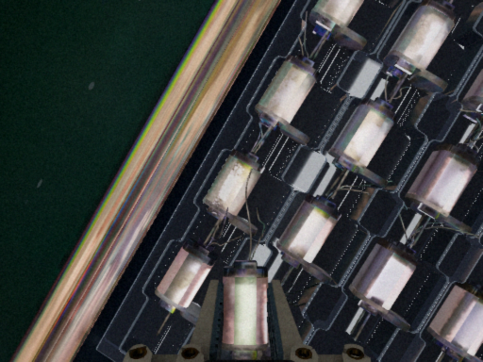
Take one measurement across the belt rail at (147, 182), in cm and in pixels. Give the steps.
Real size: about 4.2 cm
Endpoints: (119, 166), (168, 194)
Apparent size = sqrt((168 - 119)^2 + (194 - 166)^2) = 56 px
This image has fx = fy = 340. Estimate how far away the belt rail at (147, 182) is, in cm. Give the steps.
Depth = focal length * real size / apparent size = 340 * 4.2 / 56 = 25.5 cm
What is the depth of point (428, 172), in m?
0.218
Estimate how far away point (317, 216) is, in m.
0.221
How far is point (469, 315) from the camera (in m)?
0.213
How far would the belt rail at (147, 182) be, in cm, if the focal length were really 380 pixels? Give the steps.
Depth = focal length * real size / apparent size = 380 * 4.2 / 56 = 28.5 cm
